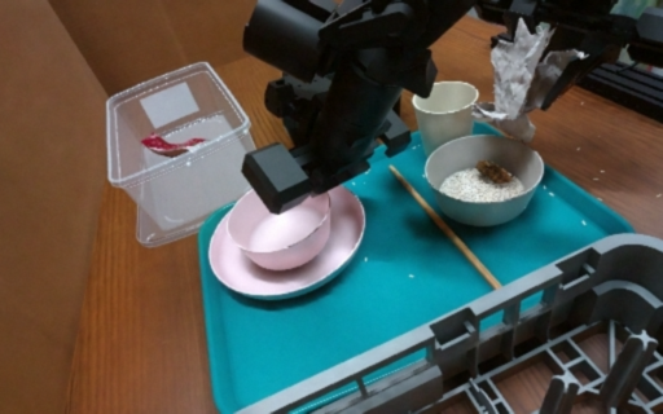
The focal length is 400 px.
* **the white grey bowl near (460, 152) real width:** 0.115 m
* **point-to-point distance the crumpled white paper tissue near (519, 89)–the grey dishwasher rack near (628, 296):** 0.205 m
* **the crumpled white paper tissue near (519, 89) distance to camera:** 0.385 m
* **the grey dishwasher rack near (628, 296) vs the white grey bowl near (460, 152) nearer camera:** the grey dishwasher rack
